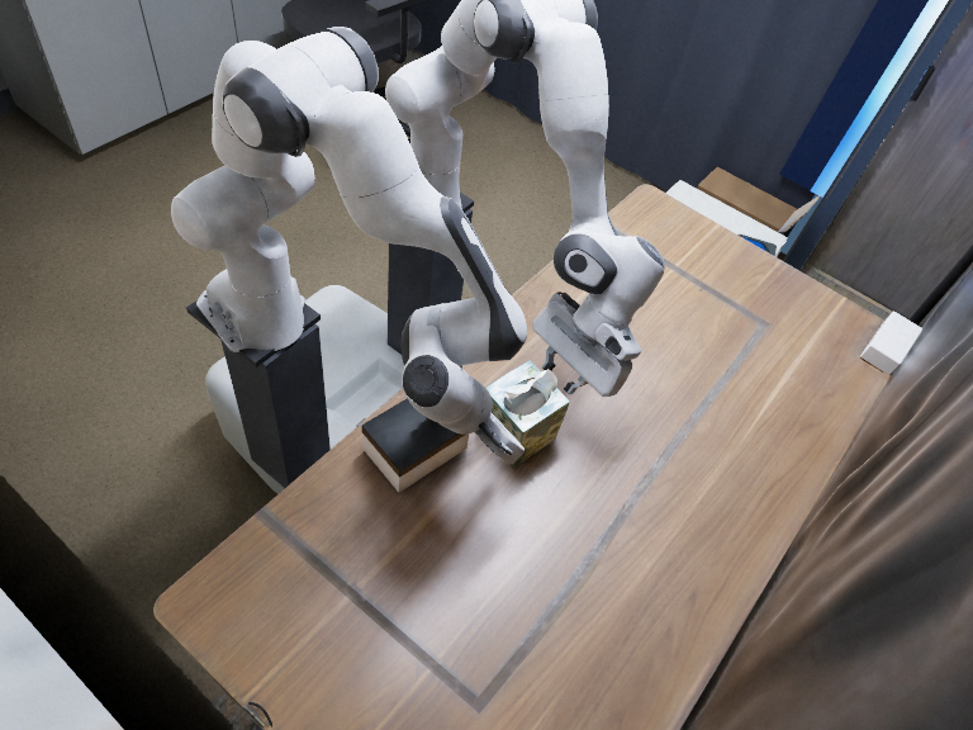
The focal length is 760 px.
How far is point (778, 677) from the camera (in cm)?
84.8
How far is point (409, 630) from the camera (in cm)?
119.8
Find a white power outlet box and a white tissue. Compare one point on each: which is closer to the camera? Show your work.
White power outlet box: pixel (887, 342), depth ≈ 163.6 cm
White tissue: pixel (545, 387), depth ≈ 136.4 cm
Depths: 136.4 < 163.6
Answer: white tissue
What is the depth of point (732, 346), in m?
1.64
